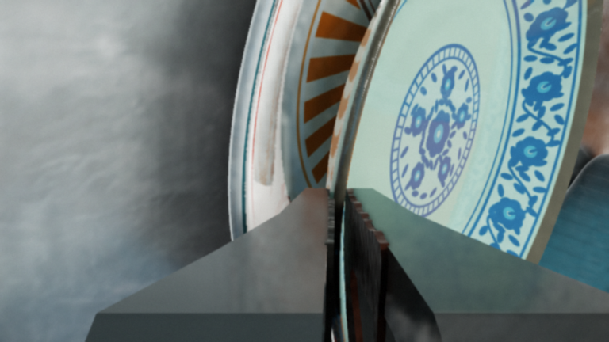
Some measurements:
Q1. Is pixel (30, 119) located more distant from the camera compared to pixel (418, 173)?
A1. No

Q2. Compare the depth of pixel (499, 82) and pixel (144, 315). Which is farther?
A2. Pixel (499, 82)

Q3. Which is nearest the camera out of pixel (590, 217) and pixel (254, 322)?
A3. Pixel (254, 322)

Q4. Distance of pixel (325, 40) from camera < 4in?
A4. No

